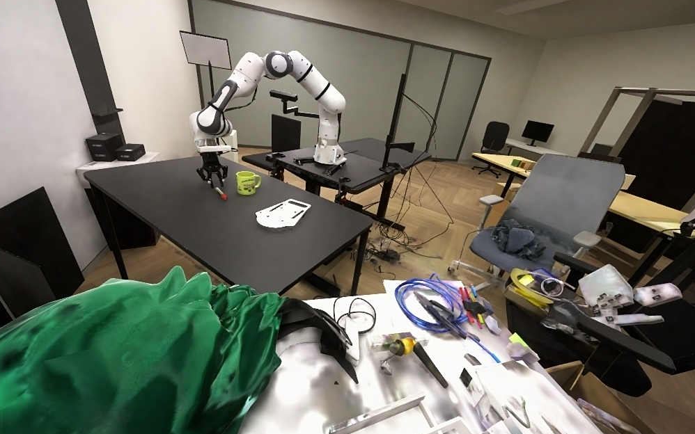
Operator: Which is the closer of the two, the spot at <578, 311> or the spot at <315, 115>?
Robot: The spot at <578, 311>
Operator: How far into the scene is the silver metal plate at <264, 219>, counting from the camera? Round it.
Robot: Around 1.0 m
Operator: whats closer to the camera the spot at <288, 140> or the black box at <132, 149>
Robot: The black box at <132, 149>
